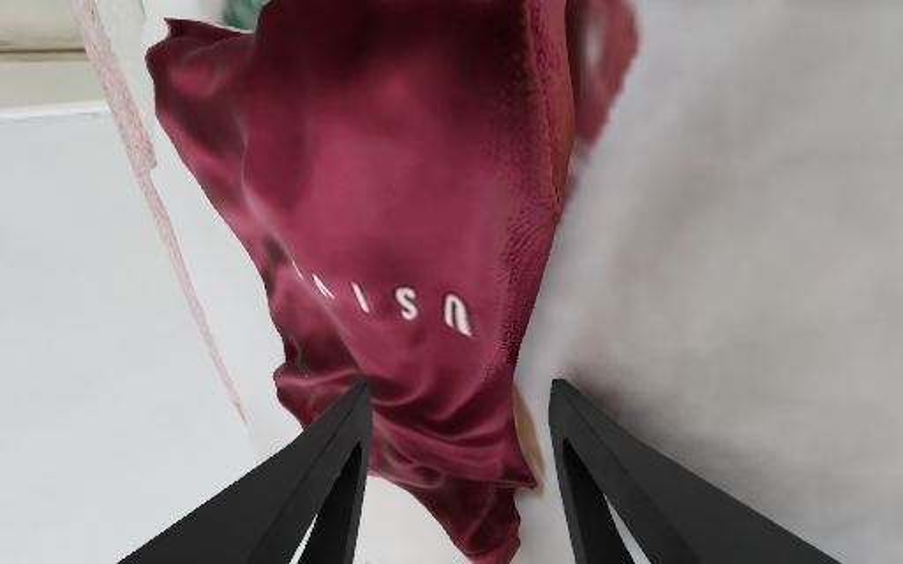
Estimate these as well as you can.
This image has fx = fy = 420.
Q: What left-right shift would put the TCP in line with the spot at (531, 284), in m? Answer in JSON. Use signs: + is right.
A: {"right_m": 0.018}
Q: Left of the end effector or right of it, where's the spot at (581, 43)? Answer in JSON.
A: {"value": "right"}
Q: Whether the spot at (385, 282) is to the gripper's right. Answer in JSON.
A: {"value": false}
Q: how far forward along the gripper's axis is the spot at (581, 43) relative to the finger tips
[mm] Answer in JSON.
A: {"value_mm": 13}
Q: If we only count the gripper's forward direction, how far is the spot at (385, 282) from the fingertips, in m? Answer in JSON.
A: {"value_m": 0.009}
